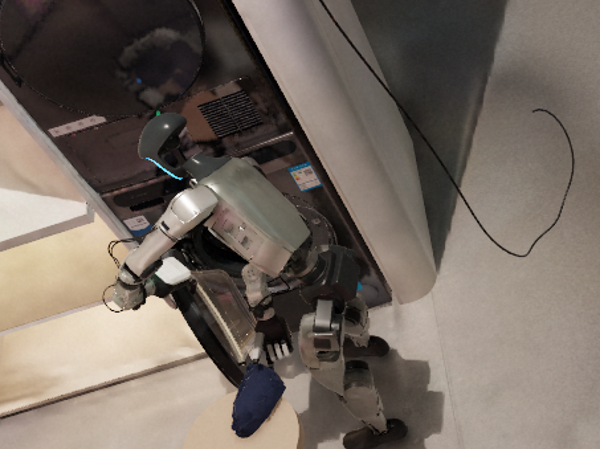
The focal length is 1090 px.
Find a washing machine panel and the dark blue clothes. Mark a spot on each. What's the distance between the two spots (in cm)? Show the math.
Washing machine panel: at (151, 194), depth ≈ 305.3 cm
Dark blue clothes: at (253, 399), depth ≈ 290.0 cm
Offset in the image plane ≈ 64.2 cm
Depth offset = 305.3 − 290.0 = 15.3 cm
Distance = √(offset in the image plane² + depth offset²) = √(64.2² + 15.3²) = 66.0 cm
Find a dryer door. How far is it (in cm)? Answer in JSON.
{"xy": [69, 57], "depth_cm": 259.2}
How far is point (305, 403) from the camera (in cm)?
348.6
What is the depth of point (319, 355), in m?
2.81
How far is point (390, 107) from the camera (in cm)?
369.2
